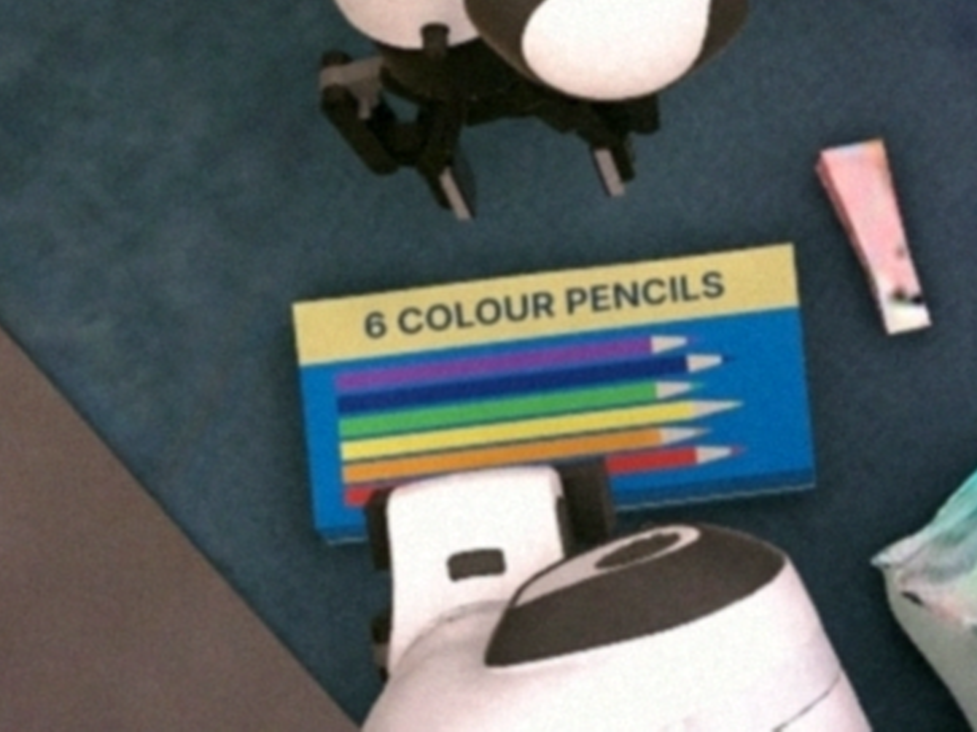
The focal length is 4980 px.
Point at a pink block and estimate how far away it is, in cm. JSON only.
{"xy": [851, 181], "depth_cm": 211.9}
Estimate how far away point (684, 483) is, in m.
2.075
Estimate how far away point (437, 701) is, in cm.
172.9
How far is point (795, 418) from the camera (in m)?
2.080
